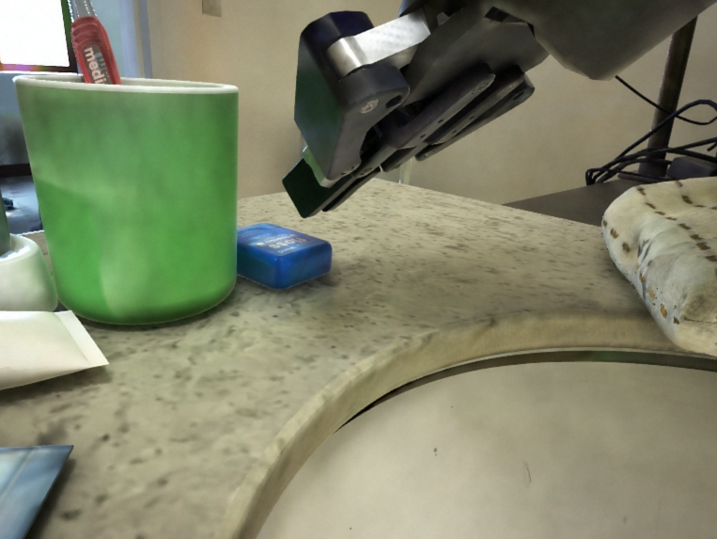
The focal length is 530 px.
depth reading for the blue floss case located at (x=310, y=255) - 24 cm.
the red toothbrush located at (x=83, y=36) or the point at (x=186, y=66) farther away - The point at (x=186, y=66).
the green mug located at (x=118, y=261) distance from viewpoint - 18 cm.
range to the white tube located at (x=48, y=345) - 16 cm.
range to the point at (x=618, y=187) - 80 cm.
measured depth of the point at (x=379, y=505) - 20 cm.
the point at (x=365, y=404) or the point at (x=475, y=537) nearer camera - The point at (x=365, y=404).
